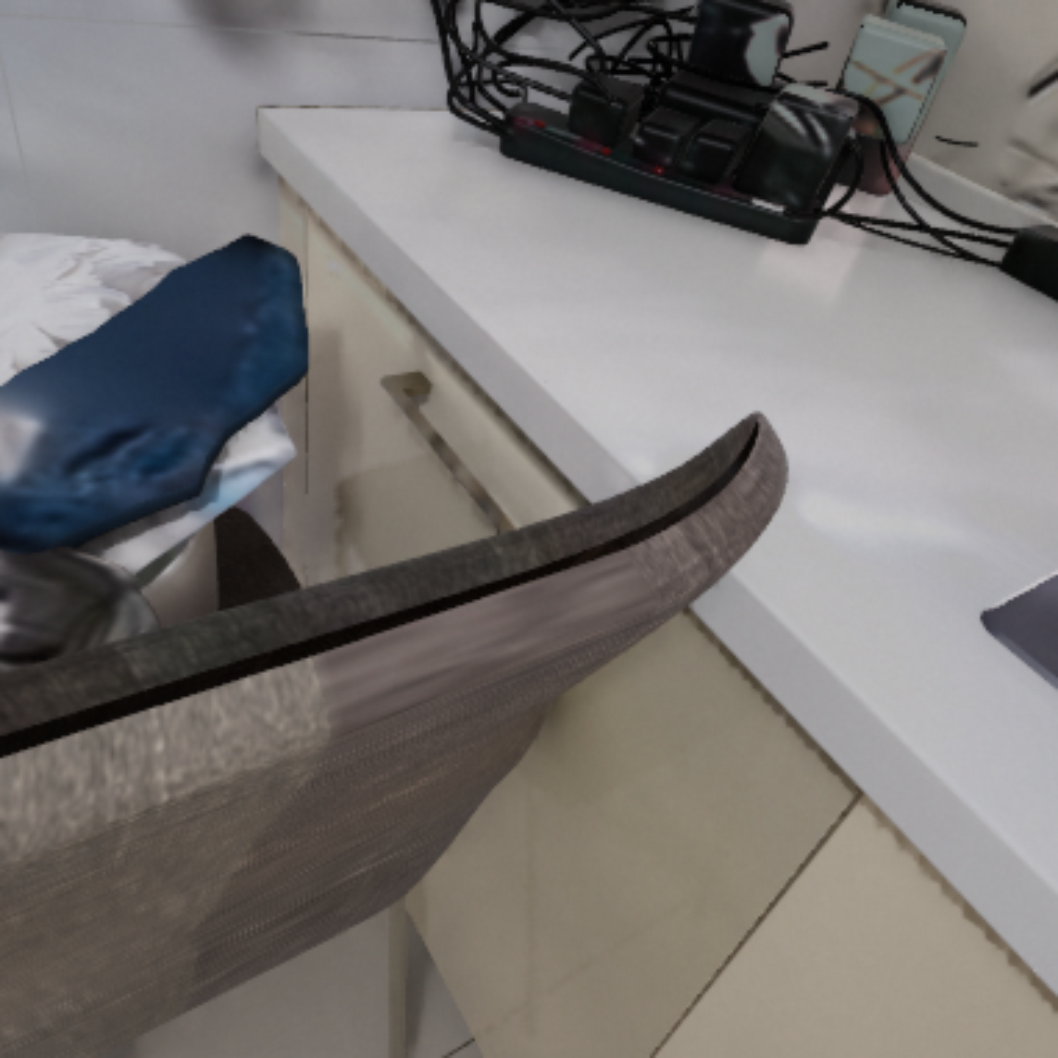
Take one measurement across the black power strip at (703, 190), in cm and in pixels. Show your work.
Real span ≈ 26.3 cm
Edges: (505, 125), (816, 228)
Span in the image = √((816 − 505)² + (228 − 125)²) = 328 px
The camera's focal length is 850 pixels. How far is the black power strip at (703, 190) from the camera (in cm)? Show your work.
Distance from the camera = focal length × real span ÷ span in the image = 850 × 26.3 ÷ 328 = 68.2 cm
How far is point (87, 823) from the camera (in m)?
0.165
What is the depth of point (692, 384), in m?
0.481
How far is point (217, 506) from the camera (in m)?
0.484
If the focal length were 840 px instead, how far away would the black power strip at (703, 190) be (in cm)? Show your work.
Distance from the camera = focal length × real span ÷ span in the image = 840 × 26.3 ÷ 328 = 67.4 cm
